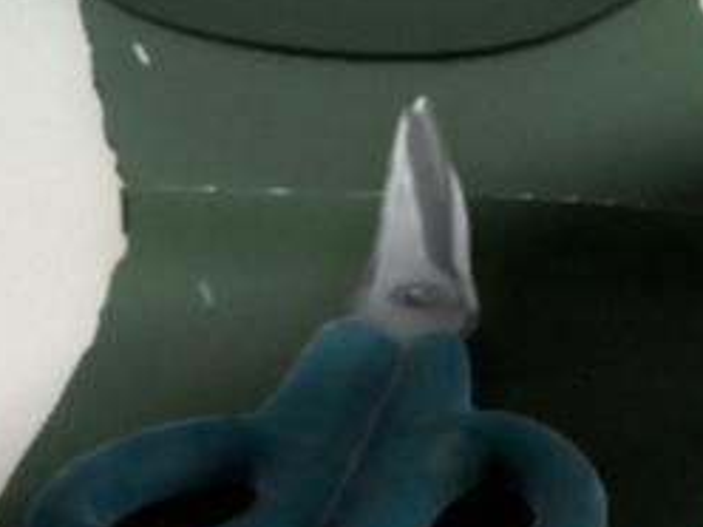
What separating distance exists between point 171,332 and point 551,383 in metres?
0.065

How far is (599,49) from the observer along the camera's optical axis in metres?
0.932

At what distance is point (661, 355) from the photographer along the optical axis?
31.67 inches

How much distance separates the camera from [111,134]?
2.935 feet

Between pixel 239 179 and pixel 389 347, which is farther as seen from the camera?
pixel 239 179

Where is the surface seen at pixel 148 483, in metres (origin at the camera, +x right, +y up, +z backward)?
(-0.030, -0.033, -0.746)

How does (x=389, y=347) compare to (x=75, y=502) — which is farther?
(x=389, y=347)

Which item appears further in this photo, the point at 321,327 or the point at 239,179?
the point at 239,179

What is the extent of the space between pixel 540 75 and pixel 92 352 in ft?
0.475

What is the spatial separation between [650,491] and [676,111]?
157mm

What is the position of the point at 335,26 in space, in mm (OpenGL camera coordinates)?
(-3, 44, -936)

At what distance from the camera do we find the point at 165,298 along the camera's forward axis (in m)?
0.827

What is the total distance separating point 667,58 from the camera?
928 mm

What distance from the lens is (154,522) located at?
75.0 cm

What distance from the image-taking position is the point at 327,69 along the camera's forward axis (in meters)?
0.924

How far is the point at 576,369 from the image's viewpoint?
0.800 metres

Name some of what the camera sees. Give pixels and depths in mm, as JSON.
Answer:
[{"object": "blue handled scissors", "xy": [401, 386], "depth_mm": 767}]

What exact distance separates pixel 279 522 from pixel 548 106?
0.651 feet
